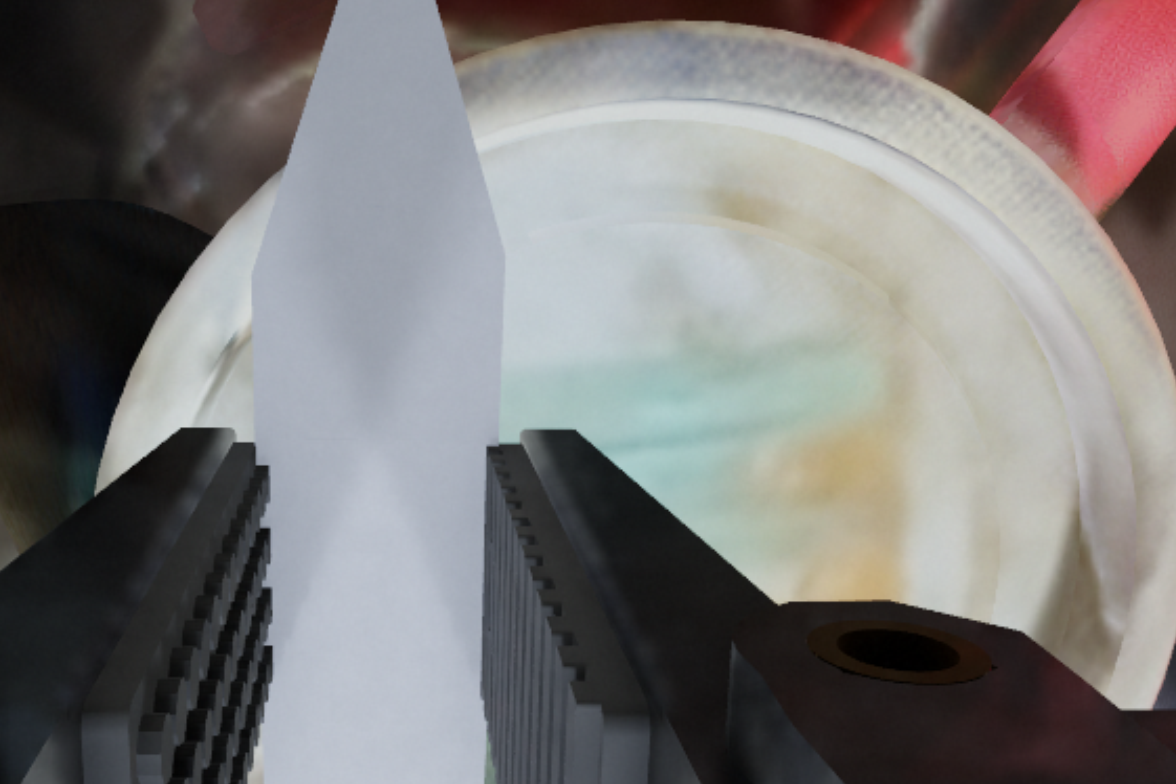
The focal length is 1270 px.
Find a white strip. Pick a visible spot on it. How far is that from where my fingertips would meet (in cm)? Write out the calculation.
Where the fingertips would meet: pixel (377, 576), depth ≈ 10.5 cm
White strip: pixel (407, 323), depth ≈ 10.1 cm
Ahead = object depth - fingertip depth = 10.1 - 10.5 = -0.4 cm
Right of the fingertips ≈ 0.2 cm
Down from the fingertips ≈ -2.0 cm
Total distance = √(ahead² + right² + down²) = √((-0.4)² + 0.2² + (-2.0)²) = 2.0 cm
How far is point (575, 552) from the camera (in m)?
0.074
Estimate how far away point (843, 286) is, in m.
0.130
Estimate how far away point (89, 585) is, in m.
0.065
